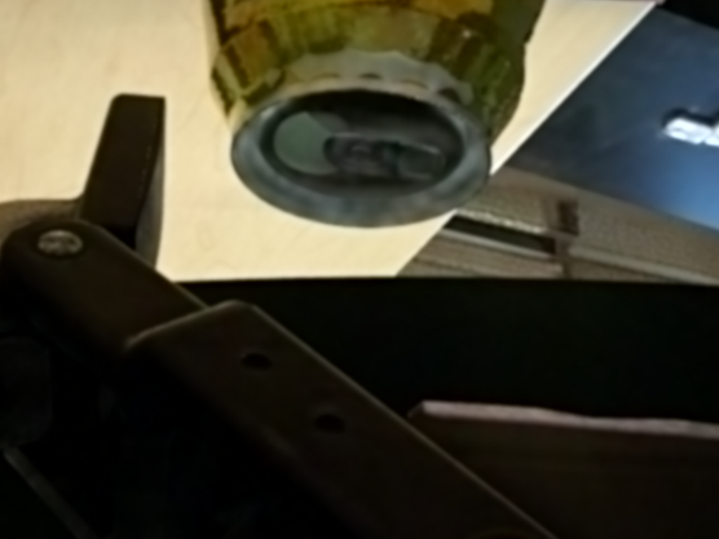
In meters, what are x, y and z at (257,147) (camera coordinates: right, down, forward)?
(-0.022, -0.026, 0.250)

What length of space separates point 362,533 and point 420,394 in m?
0.188

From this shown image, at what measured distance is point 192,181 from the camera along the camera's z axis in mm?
491

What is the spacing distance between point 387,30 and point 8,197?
0.328 meters

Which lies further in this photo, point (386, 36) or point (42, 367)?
point (386, 36)

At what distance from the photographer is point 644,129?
993 millimetres

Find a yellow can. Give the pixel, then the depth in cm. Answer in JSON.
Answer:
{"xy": [352, 95], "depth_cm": 22.7}

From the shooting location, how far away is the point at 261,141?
244 millimetres

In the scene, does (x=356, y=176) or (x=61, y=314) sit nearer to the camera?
(x=61, y=314)

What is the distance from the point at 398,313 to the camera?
28.1cm

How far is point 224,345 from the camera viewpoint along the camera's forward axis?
94 mm

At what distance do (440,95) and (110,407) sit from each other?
11.9 cm

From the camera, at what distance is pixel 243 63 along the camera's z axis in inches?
9.16

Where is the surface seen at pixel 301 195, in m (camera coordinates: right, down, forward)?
(-0.013, -0.016, 0.262)

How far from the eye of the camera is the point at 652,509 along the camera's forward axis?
0.309 feet

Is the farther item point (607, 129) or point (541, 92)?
point (607, 129)

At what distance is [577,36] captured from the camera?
39.6cm
